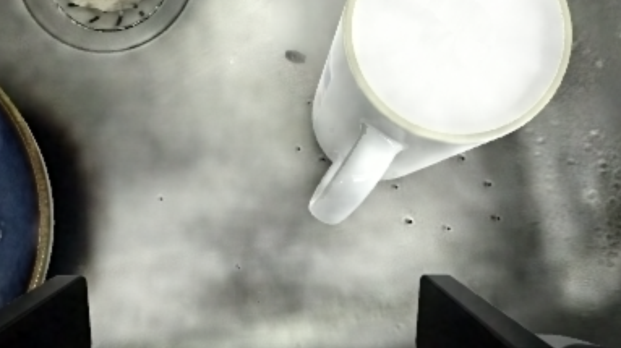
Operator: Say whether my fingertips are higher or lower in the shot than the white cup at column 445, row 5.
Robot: Lower.
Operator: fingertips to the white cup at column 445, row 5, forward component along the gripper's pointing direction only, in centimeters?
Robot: Roughly 3.7 cm.
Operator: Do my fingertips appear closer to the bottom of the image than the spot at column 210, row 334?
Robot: No.
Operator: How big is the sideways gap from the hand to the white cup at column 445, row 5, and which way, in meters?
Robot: Right 0.068 m.
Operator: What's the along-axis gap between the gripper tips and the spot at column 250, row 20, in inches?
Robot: Roughly 5.5 in.
